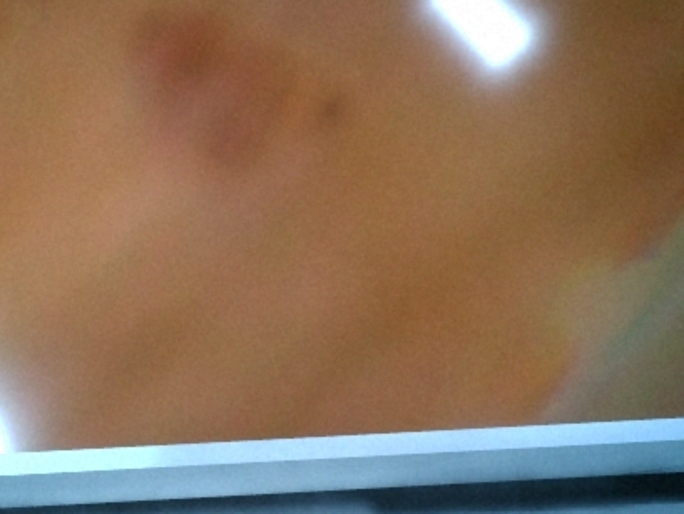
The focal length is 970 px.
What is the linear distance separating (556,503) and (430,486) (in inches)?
0.90

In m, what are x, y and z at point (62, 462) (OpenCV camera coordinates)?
(-0.026, 0.019, 0.089)

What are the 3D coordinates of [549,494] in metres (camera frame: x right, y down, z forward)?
(0.037, 0.043, 0.178)

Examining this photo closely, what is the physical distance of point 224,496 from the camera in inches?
6.83

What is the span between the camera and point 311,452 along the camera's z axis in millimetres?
91

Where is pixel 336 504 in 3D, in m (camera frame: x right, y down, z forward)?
(-0.001, 0.045, 0.175)

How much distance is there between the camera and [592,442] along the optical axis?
93 mm

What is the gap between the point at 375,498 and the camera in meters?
0.175

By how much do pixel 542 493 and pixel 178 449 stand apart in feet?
0.344

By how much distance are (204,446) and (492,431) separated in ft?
0.089

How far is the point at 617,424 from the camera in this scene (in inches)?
3.68

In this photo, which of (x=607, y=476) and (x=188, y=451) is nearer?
(x=188, y=451)

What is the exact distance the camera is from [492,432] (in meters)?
0.092

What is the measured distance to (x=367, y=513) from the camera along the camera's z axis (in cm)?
17.5

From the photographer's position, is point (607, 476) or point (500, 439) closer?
point (500, 439)

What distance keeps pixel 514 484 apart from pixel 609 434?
8.8 centimetres

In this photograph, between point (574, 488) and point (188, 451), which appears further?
point (574, 488)

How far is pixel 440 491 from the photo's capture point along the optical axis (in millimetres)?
176

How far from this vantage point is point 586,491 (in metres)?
0.178

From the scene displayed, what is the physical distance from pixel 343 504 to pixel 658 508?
5.7 cm
